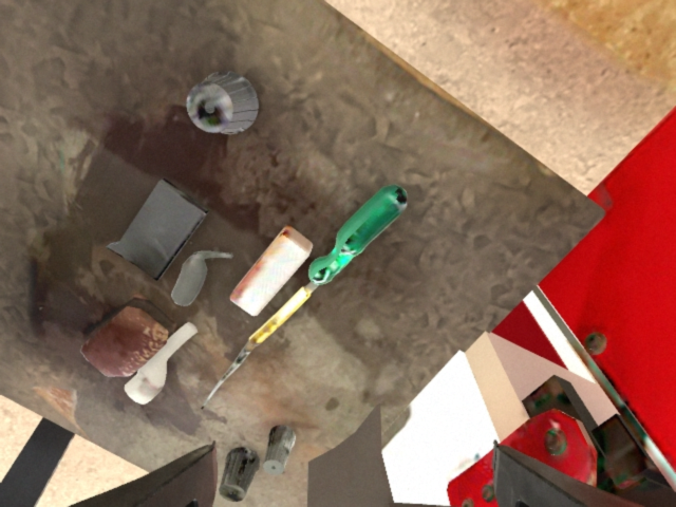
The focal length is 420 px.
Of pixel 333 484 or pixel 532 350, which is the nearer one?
pixel 333 484

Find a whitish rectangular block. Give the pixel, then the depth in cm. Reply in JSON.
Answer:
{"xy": [256, 281], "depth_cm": 40.8}

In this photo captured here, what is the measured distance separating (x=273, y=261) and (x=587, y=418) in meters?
0.29

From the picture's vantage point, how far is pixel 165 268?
0.43 metres

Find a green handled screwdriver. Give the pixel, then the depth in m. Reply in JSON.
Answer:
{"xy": [354, 228], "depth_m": 0.372}

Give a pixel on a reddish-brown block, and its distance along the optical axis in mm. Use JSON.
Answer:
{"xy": [116, 345], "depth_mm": 469}

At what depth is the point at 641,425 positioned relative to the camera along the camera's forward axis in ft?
0.93

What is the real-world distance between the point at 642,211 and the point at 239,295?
14.44 inches

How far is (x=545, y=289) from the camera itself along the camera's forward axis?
1.337 feet

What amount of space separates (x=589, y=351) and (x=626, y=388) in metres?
0.04

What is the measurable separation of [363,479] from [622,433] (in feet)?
0.59

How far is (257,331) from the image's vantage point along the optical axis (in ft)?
1.49

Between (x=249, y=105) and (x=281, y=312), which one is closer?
(x=249, y=105)

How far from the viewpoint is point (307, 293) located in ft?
1.38

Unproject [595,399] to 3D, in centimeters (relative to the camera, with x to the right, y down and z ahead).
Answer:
(27.9, 15.9, 45.7)

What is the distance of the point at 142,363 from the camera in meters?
0.48

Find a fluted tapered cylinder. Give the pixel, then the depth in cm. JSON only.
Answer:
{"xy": [213, 110], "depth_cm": 33.8}

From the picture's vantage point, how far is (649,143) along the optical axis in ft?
1.24

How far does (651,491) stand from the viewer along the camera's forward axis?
277 mm

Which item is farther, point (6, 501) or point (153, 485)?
point (6, 501)

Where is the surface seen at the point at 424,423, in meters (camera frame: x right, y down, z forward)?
(0.092, 0.182, 0.451)

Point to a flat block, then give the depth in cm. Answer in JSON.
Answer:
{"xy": [153, 221], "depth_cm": 41.2}
